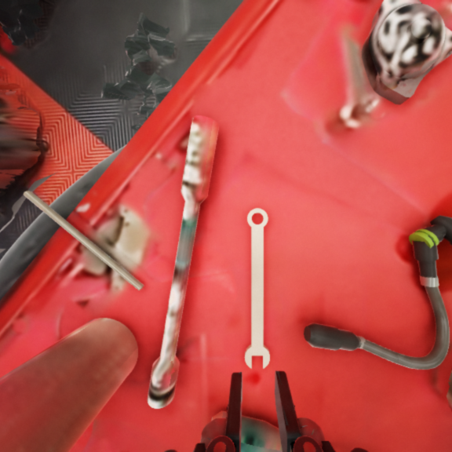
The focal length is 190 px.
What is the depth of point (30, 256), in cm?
19.4
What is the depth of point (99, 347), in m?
0.150
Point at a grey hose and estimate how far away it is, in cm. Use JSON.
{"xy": [434, 361], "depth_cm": 16.2}
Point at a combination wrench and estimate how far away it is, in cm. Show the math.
Pixel: (259, 272)
Edge pixels: (257, 208), (257, 355)
Size in pixels = 355 − 208 = 147 px
Actual size ≈ 13.9 cm
Depth = focal length × actual size / size in pixels = 190 × 13.9 / 147 = 18.0 cm
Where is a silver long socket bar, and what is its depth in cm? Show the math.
Pixel: (206, 145)
Edge pixels: (158, 408), (206, 116)
Size in pixels = √((206 − 158)² + (408 − 116)²) = 296 px
Actual size ≈ 24.8 cm
Depth = focal length × actual size / size in pixels = 190 × 24.8 / 296 = 15.9 cm
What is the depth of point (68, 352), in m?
0.136
